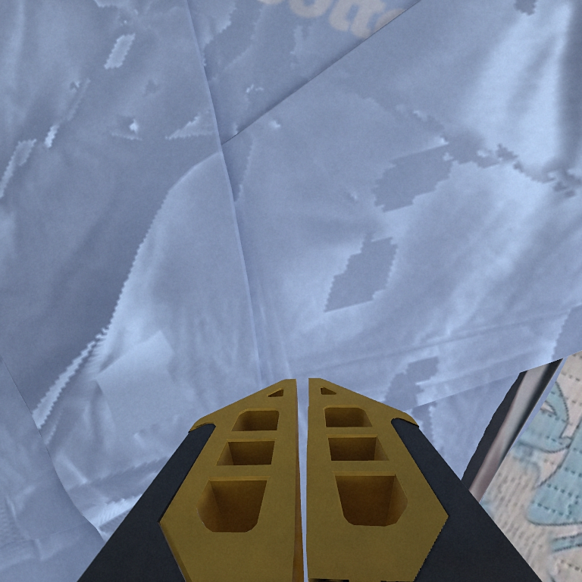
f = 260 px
Camera view: pixel (367, 17) left or right of the gripper? Tell me briefly. Right!
gripper to pixel (128, 169): go left or go right? Tell me briefly. The answer is left.
How far to the left or right of where the gripper is pointing is pixel (554, 79) (mm)? Tell me briefly. Something like 116 mm right.
How much up or down, in tool terms, separates the jaws' aim from pixel (554, 79) (mm)? Tell me briefly. Go 107 mm up.
What is the forward (approach-axis) distance from the jaw tips to pixel (367, 17) (mm)? Tell me briefly. Around 123 mm to go.
Vertical offset of pixel (367, 17) w.r.t. gripper axis, gripper frame. Report lengths in mm. Tell me briefly. Roughly 142 mm up.
